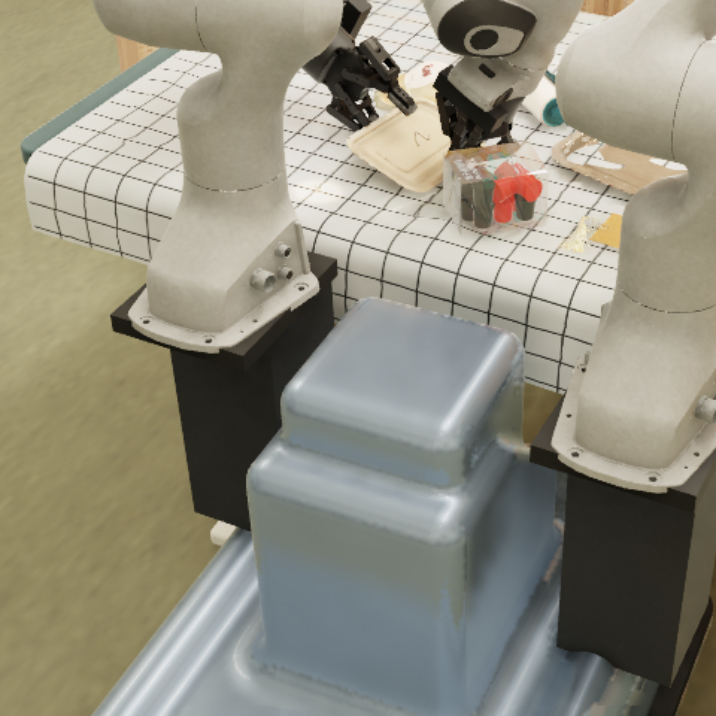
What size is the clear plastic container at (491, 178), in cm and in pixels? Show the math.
Actual size ≈ 10.8 cm
Edges: (490, 146), (501, 232)
Apparent size = √((501 − 490)² + (232 − 146)²) = 87 px
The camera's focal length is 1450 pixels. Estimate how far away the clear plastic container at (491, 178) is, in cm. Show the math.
Depth = focal length × actual size / apparent size = 1450 × 10.8 / 87 = 180.0 cm
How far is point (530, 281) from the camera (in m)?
1.68
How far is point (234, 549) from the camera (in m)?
1.79
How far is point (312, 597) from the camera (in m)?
1.55
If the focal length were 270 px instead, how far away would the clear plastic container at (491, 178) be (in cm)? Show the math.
Depth = focal length × actual size / apparent size = 270 × 10.8 / 87 = 33.5 cm
